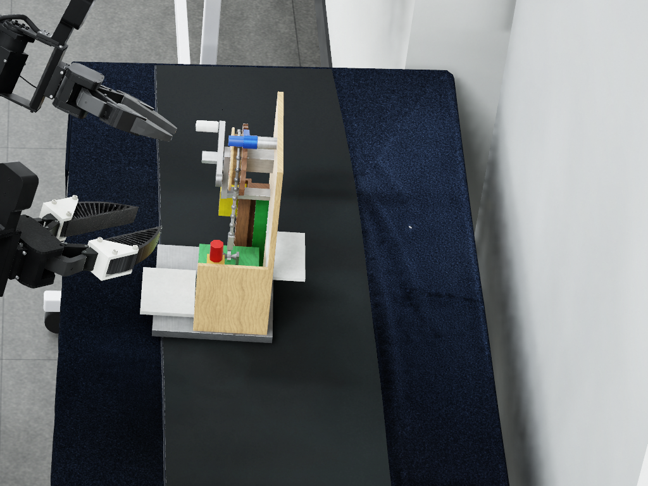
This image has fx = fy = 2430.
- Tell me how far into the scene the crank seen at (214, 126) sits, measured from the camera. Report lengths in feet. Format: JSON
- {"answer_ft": 10.7}
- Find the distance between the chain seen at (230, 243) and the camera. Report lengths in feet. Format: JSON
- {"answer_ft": 10.9}
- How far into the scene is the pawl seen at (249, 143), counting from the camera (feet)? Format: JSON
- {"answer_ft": 10.5}
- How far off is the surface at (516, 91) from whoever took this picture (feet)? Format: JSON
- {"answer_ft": 12.3}
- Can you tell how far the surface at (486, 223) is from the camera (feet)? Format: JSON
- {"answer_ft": 13.1}
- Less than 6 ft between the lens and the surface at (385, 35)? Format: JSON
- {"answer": false}
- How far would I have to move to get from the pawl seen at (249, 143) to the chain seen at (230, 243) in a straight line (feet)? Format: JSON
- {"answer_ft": 0.6}
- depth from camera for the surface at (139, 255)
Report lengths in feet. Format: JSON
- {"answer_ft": 10.2}
